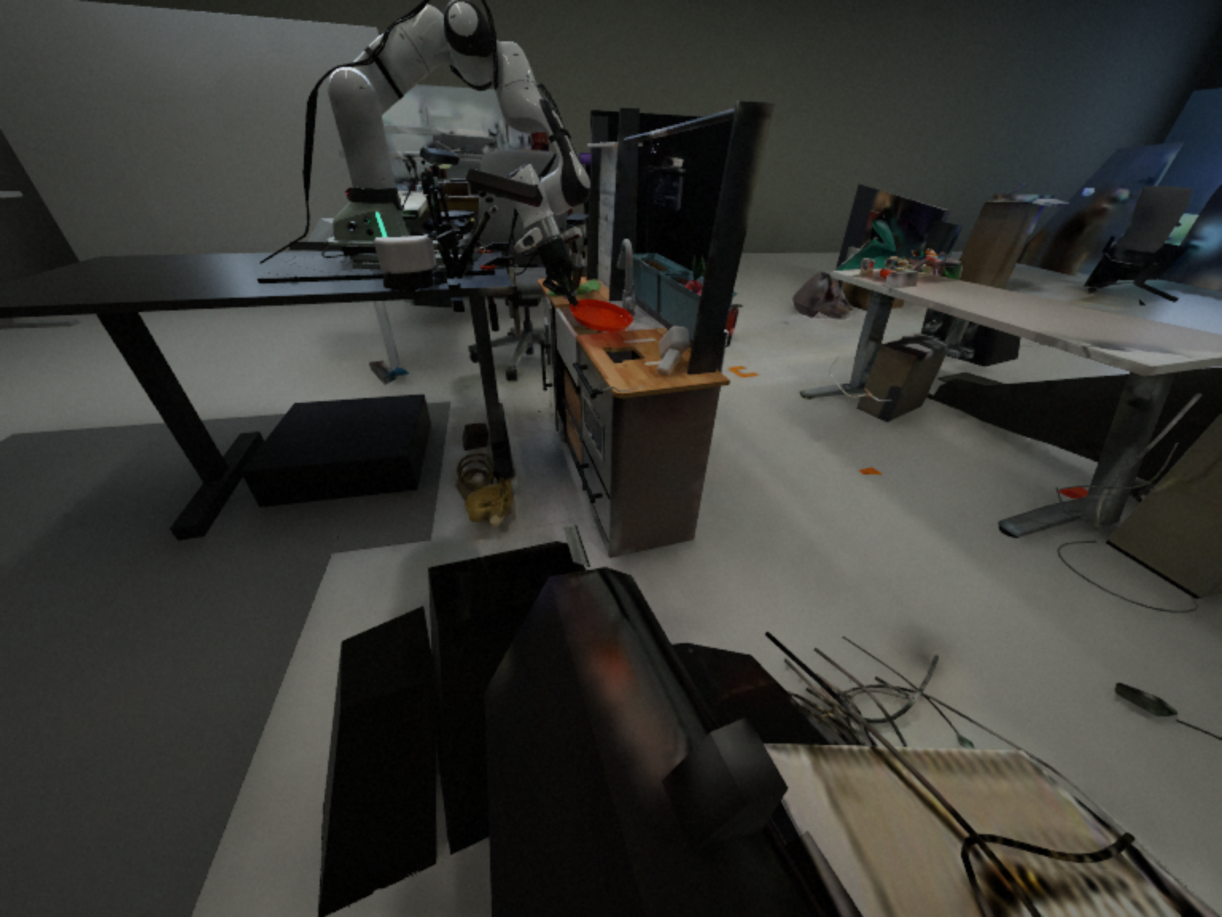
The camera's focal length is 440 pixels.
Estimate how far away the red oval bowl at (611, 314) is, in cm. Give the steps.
True span ≈ 18.2 cm
Edge pixels: (569, 309), (631, 322)
Span in the image = √((631 − 569)² + (322 − 309)²) = 63 px
Distance from the camera = focal length × true span ÷ span in the image = 440 × 18.2 ÷ 63 = 127.1 cm
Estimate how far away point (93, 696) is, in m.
0.96
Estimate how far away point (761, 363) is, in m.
2.70
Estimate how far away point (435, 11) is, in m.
1.08
